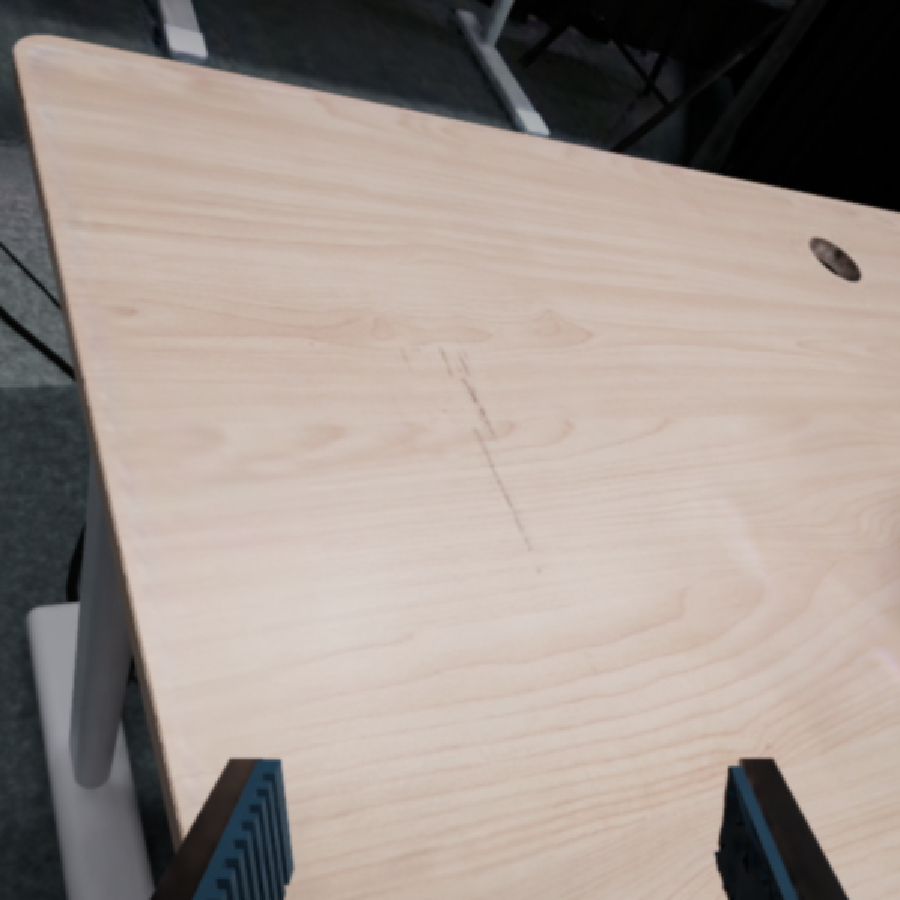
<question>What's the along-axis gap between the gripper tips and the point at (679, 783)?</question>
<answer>That'd be 138 mm.</answer>
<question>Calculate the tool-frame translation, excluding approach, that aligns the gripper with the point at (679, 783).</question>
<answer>Move the gripper 65 mm right and 98 mm down.</answer>
